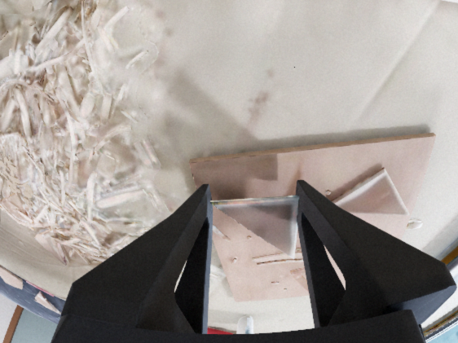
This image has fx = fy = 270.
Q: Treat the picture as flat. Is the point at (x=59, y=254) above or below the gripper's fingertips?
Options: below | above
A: below
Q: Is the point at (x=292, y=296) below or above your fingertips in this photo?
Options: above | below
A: below
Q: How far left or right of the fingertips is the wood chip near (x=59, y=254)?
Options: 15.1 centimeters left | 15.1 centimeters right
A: 15.1 centimeters left
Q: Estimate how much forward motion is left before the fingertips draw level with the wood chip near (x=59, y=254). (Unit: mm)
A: 6 millimeters
